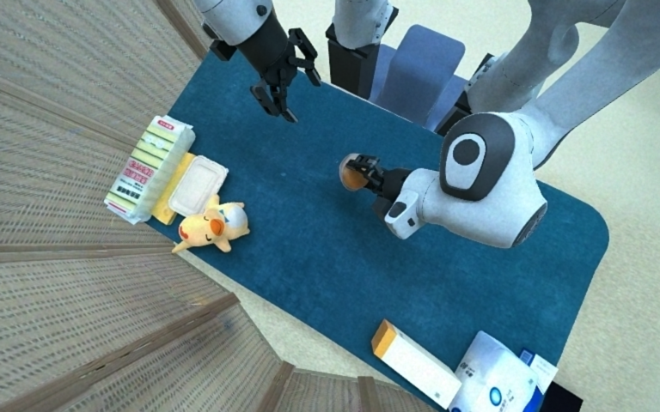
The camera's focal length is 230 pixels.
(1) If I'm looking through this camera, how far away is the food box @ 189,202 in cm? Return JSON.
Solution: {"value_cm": 69.8}
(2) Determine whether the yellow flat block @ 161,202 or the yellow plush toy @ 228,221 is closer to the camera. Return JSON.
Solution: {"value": "yellow plush toy"}
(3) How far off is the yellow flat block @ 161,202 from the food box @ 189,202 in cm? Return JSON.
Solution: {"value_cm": 10.2}
